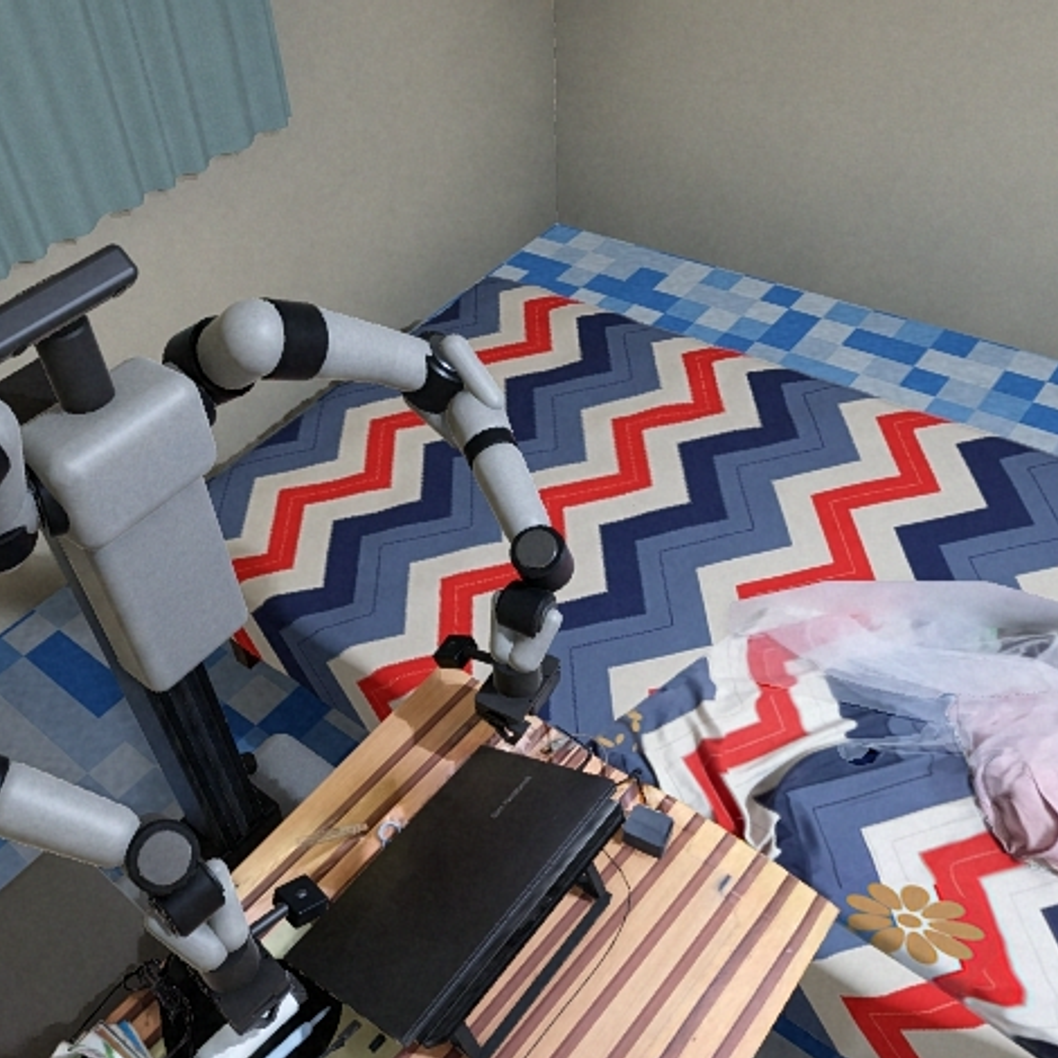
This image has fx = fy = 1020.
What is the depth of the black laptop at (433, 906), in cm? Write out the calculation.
Real size ≈ 34.5 cm
Endpoints: (343, 1003), (565, 766)
Apparent size = √((565 − 343)² + (1003 − 766)²) = 325 px
Depth = focal length × real size ÷ apparent size = 1020 × 34.5 ÷ 325 = 108.3 cm
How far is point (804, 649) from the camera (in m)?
1.635
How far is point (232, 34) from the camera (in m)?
2.397
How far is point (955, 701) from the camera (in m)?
1.543
